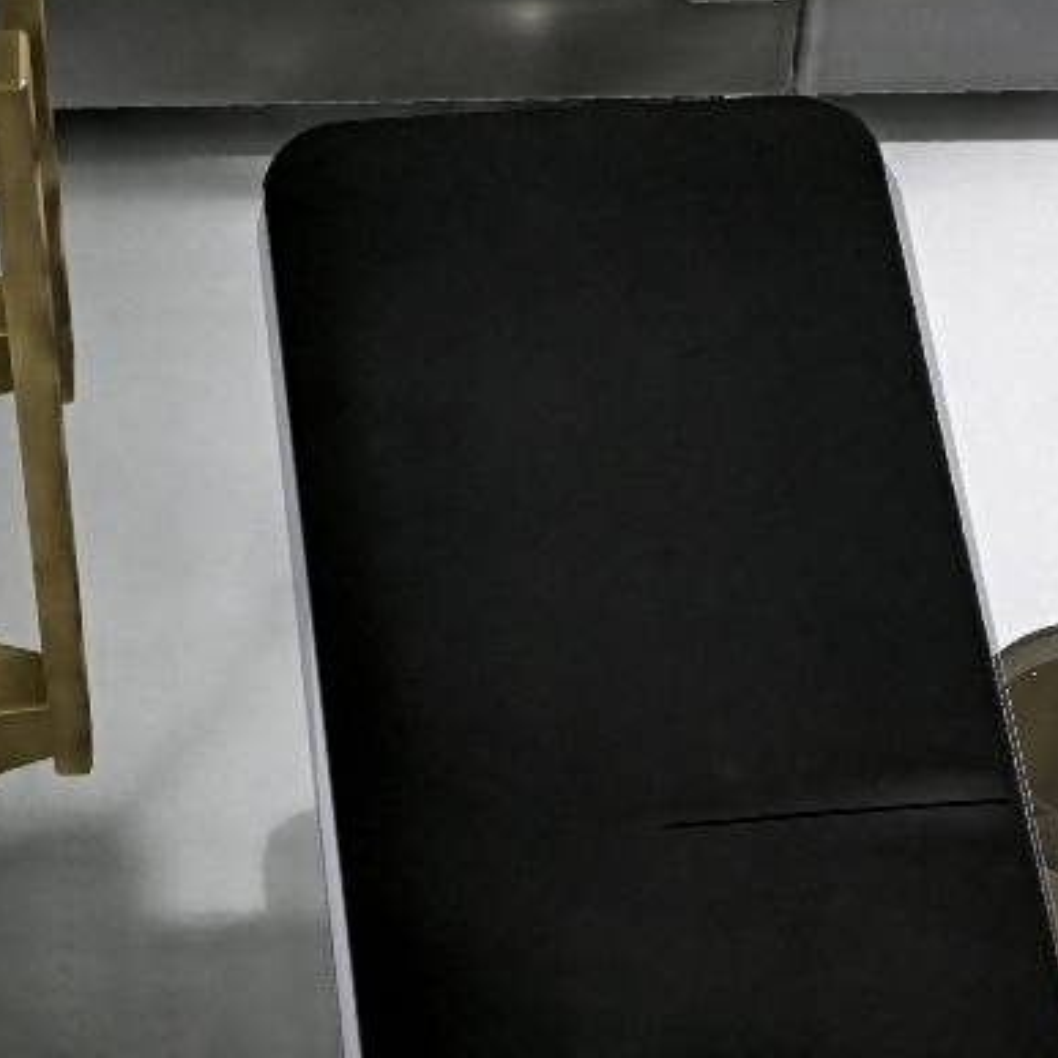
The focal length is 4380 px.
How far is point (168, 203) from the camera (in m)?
1.212
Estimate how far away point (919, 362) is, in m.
0.870
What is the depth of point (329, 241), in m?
0.875
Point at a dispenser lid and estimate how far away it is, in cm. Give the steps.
Pixel: (750, 684)
Edge pixels: (312, 634), (970, 559)
Size in pixels = sqrt((970 - 312)^2 + (634 - 559)^2) = 662 px
Real size: about 12.7 cm
Distance = focal length * real size / size in pixels = 4380 * 12.7 / 662 = 84.0 cm
